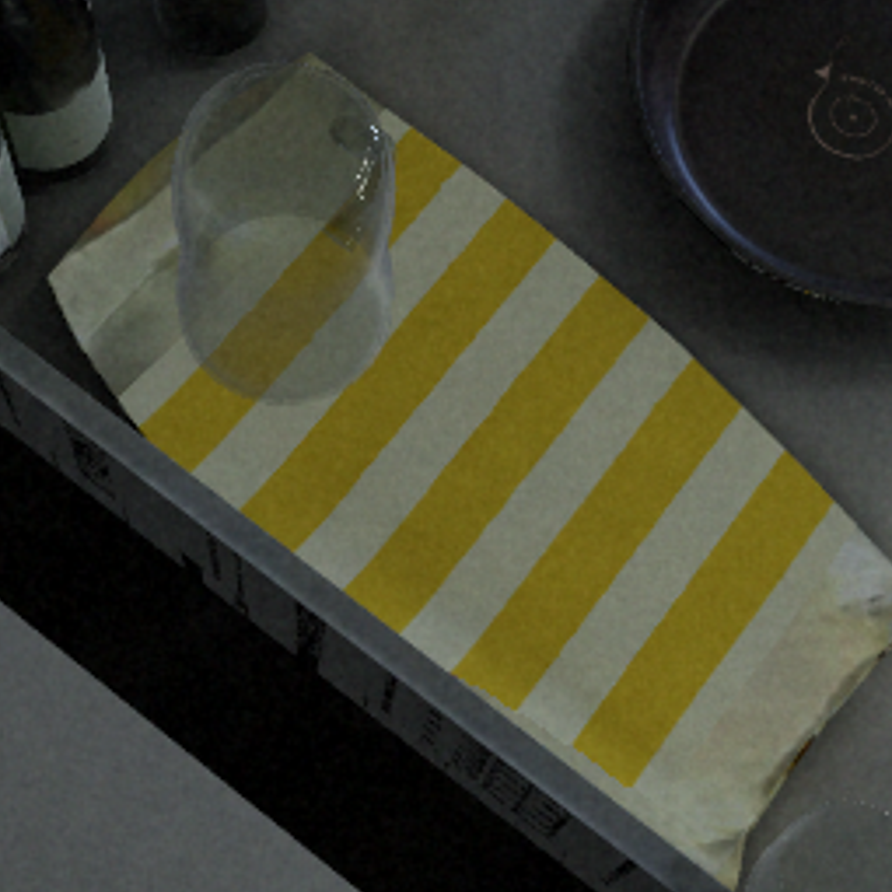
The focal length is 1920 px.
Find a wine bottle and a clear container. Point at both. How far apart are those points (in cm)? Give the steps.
Wine bottle: pixel (50, 110), depth ≈ 110.5 cm
Clear container: pixel (320, 194), depth ≈ 95.5 cm
Gap across the image ≈ 17.3 cm
Depth gap = 110.5 - 95.5 = 15.0 cm
Total distance = √(gap across the image² + depth gap²) = √(17.3² + 15.0²) = 22.9 cm
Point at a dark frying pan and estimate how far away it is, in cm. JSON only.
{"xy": [841, 82], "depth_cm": 125.5}
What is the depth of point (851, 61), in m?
1.262
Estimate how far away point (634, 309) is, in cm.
118.0
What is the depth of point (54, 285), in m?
1.134
